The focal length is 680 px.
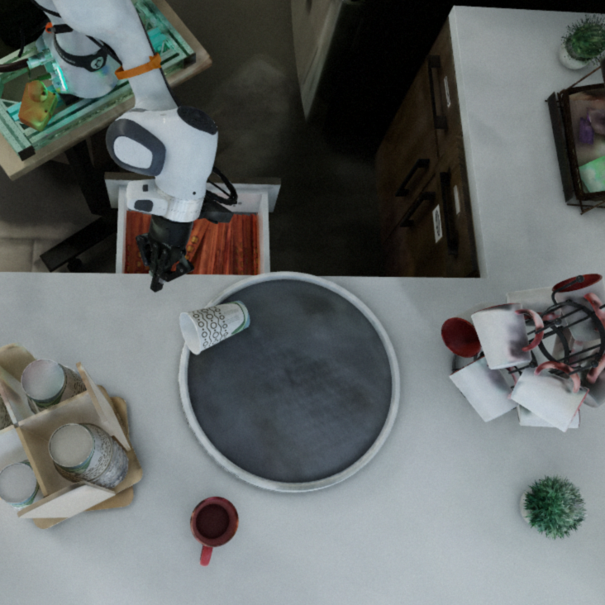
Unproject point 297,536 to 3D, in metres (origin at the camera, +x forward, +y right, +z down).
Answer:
(1.325, -0.010, 0.464)

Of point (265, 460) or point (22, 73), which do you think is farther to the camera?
point (22, 73)

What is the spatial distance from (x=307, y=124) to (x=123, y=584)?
186.2cm

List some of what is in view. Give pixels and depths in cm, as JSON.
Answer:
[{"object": "grey tray", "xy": [312, 420], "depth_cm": 137.5}, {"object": "small mug", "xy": [208, 517], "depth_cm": 130.1}, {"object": "hanging mug", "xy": [505, 335], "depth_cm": 120.5}, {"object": "patterned paper cup", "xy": [226, 316], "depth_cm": 133.5}, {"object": "black mug tree", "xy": [543, 350], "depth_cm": 118.9}]

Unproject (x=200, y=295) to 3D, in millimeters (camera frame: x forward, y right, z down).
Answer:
(1441, -220, -15)

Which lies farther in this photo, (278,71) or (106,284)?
(278,71)

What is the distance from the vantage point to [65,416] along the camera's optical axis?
0.95 meters

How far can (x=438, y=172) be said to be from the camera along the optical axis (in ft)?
5.99

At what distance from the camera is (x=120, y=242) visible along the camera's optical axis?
151.6 centimetres

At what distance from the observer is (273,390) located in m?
1.38

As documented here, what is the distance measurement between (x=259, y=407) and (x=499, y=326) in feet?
1.61

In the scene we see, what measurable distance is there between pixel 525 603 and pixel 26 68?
1642 mm

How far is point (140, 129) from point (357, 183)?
157.2 cm

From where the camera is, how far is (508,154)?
1676 millimetres

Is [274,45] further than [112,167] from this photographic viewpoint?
Yes

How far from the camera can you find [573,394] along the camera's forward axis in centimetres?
118.0

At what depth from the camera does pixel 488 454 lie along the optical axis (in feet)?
4.73

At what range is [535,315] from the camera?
118.6 centimetres
